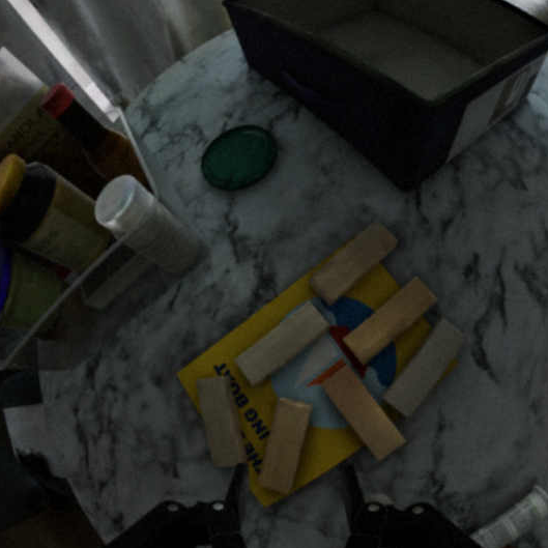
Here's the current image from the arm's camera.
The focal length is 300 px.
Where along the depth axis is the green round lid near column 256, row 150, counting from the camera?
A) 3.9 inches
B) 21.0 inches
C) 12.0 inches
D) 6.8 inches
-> C
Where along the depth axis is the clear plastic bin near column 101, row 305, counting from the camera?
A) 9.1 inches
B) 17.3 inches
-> A
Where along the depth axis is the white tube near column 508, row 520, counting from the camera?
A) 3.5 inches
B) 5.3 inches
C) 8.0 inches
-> B
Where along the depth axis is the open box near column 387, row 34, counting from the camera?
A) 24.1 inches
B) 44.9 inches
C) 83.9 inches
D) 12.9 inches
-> D
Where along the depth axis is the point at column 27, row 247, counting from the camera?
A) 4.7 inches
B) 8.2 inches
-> B
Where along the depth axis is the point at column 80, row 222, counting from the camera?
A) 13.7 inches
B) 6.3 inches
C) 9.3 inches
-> C
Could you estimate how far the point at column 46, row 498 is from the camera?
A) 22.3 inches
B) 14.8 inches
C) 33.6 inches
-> A
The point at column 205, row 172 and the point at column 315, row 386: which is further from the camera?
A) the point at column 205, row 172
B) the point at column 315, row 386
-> A
